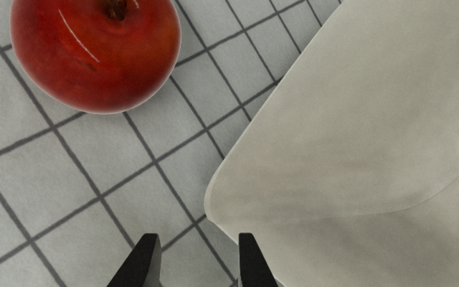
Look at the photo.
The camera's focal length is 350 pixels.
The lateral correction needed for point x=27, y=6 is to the left.
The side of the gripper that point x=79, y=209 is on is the left.
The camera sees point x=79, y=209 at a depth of 19.5 cm.
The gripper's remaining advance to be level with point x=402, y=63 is 5.6 cm.
